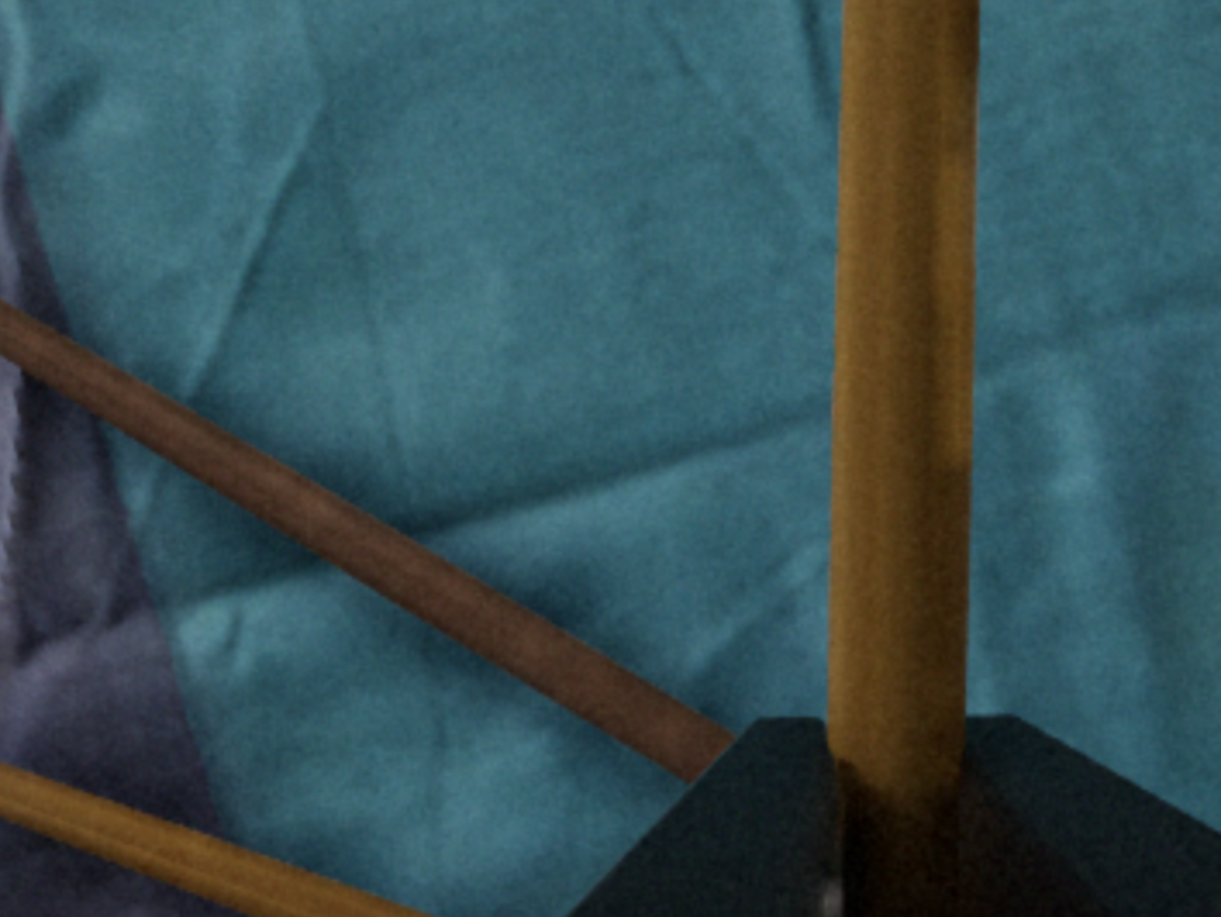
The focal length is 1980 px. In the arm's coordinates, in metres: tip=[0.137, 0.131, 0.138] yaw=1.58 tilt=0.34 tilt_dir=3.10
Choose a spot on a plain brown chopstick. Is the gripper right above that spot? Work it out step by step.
Plain brown chopstick: at (91, 377)
Going straight down, the gripper lands at: (764, 653)
Offset right in the image ≈ -0.074 m
Offset up in the image ≈ 0.033 m
Image right, in the arm's axes = (cos(yaw), sin(yaw)) = (cos(1.58), sin(1.58)) = (-0.009, 1.000)
Image up, in the arm's axes = (-sin(yaw), cos(yaw)) = (-1.000, -0.009)
Move = offset right × image right + offset up × image up = -0.074 × (-0.009, 1.000) + 0.033 × (-1.000, -0.009) = (-0.032, -0.074) m
Goal = tip + move = (0.137, 0.131) + (-0.032, -0.074) = (0.105, 0.057) m
Length of the move = √((-0.032)² + (-0.074)²) = 0.081 m
Lined up (within 0.02 m)? 0.081 ≥ 0.02, so no
